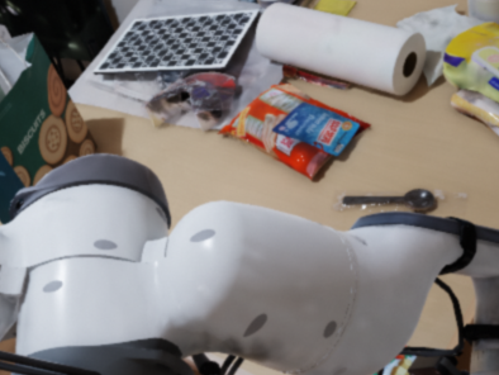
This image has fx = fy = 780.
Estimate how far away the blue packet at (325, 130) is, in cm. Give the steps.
Physical size ≈ 11.9 cm
Opposite edges: (286, 115), (350, 140)
Apparent size = √((350 - 286)² + (140 - 115)²) = 69 px
Distance = focal length · physical size / apparent size = 780 · 11.9 / 69 = 134.5 cm
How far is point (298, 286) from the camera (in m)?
0.502
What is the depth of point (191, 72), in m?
1.531
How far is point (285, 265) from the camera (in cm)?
50.1
